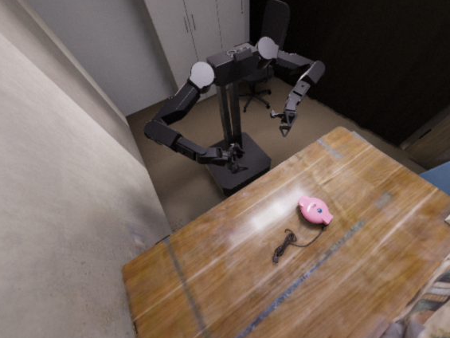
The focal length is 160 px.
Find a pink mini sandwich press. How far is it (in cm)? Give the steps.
Location: (309, 208)
Edges: (311, 223), (318, 198)
Size in the image = √((318 − 311)² + (223 − 198)²) = 26 px
Real size ≈ 12.2 cm
Depth = focal length × real size / size in the image = 160 × 12.2 / 26 = 75.1 cm
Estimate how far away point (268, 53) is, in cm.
89.9
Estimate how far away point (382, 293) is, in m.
0.624
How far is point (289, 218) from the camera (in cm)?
80.1
